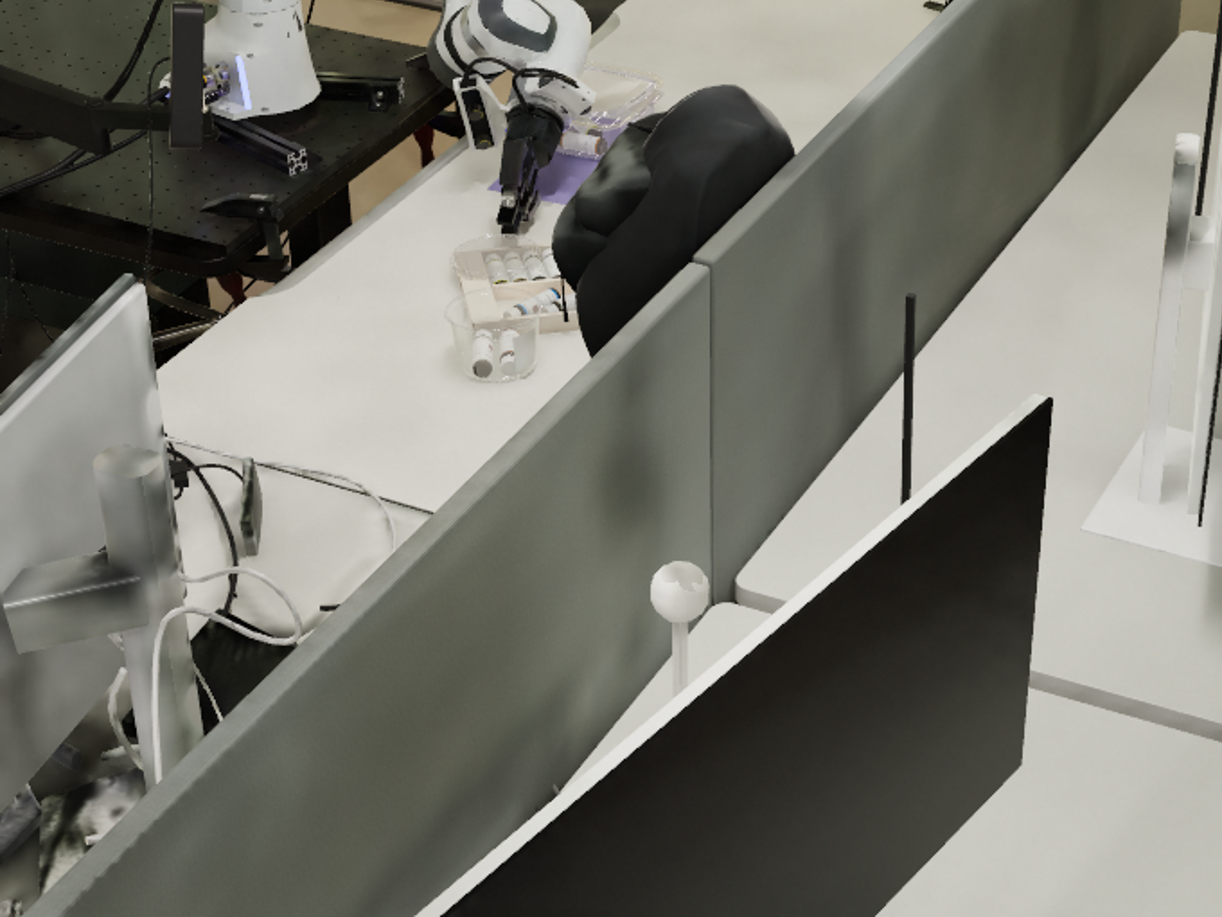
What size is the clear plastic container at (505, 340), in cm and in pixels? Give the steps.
Actual span ~ 10.1 cm
Edge pixels: (452, 334), (538, 334)
Apparent span = 538 - 452 = 86 px
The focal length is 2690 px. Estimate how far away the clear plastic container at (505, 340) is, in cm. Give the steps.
Distance from the camera = focal length * actual span / apparent span = 2690 * 10.1 / 86 = 315.9 cm
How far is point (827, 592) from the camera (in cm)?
183.0
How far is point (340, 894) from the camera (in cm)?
220.4
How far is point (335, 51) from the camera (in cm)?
392.2
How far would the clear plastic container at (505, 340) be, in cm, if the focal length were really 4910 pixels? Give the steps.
Distance from the camera = focal length * actual span / apparent span = 4910 * 10.1 / 86 = 576.6 cm
